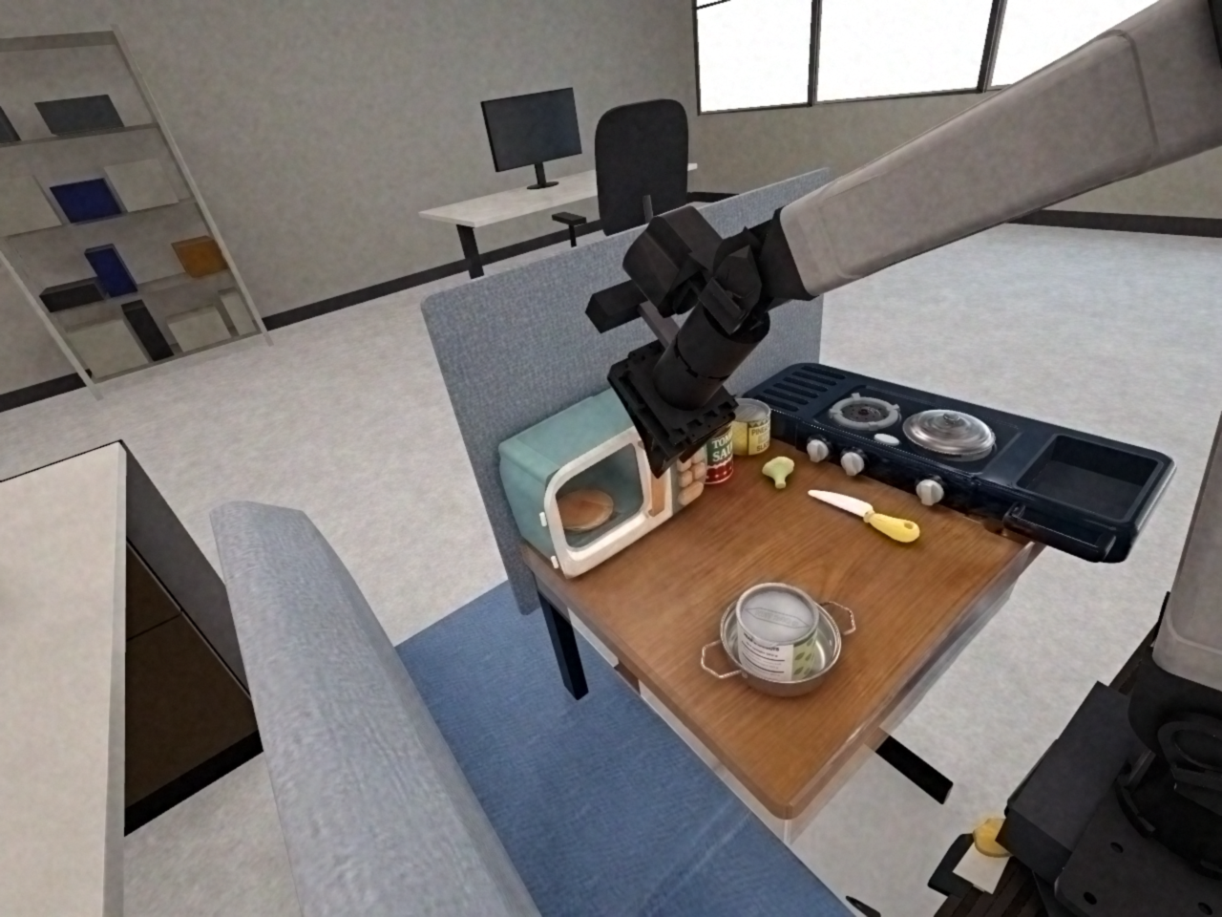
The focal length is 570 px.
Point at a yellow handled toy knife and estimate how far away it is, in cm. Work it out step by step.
Location: (907, 527)
Edge pixels: (808, 491), (918, 536)
Apparent size = sqrt((918 - 808)^2 + (536 - 491)^2) = 119 px
Actual size ≈ 13.2 cm
Depth = focal length * actual size / apparent size = 570 * 13.2 / 119 = 63.2 cm
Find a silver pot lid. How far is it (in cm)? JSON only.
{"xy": [947, 439], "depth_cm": 64.3}
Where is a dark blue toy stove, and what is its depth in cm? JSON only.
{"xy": [830, 406], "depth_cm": 77.7}
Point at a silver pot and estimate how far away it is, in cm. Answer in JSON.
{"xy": [829, 634], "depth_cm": 49.8}
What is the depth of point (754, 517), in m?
0.671
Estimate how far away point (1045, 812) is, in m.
0.370
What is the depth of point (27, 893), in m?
0.455
